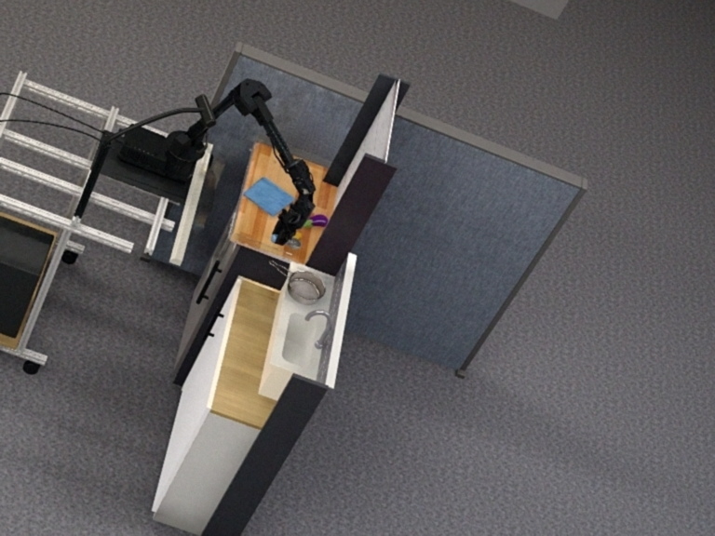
I want to know how far the white panel seen at <195, 418> is from the camera. roughly 4.46 m
camera to the silver saucepan seen at <313, 288> longer than camera to point <208, 78>? no
10 m — is the blue cloth seen at <263, 193> closer than that to the camera? yes
The dark grey door seen at <195, 314> and point <470, 109>: which of them is farther from the lens? point <470, 109>
